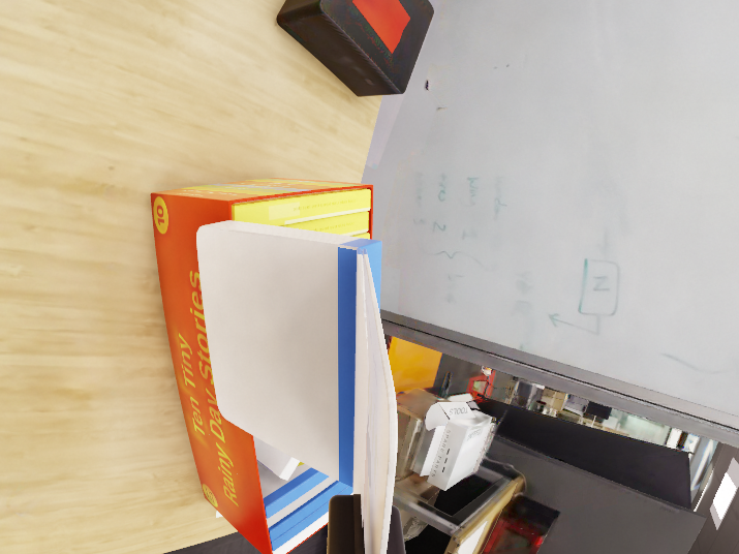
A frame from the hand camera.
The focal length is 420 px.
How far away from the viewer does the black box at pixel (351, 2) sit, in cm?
~26.8cm.
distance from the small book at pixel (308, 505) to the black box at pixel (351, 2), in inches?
~14.7in.
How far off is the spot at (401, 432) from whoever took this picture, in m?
~1.931m.
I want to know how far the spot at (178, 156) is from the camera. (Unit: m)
~0.249m.
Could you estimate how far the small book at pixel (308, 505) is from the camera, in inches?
~10.9in.
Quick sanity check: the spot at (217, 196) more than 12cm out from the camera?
Yes.
